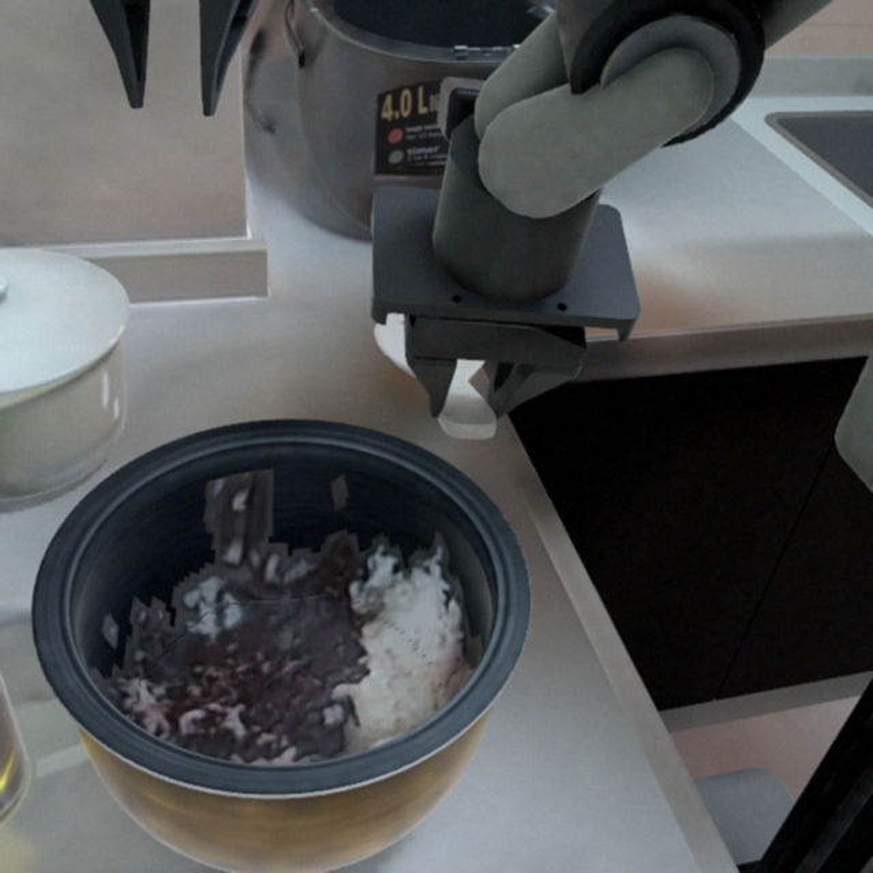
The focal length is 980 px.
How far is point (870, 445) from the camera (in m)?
0.59
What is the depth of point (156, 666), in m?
0.57
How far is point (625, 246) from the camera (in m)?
0.39
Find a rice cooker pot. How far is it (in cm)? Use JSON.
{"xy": [236, 524], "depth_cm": 58.7}
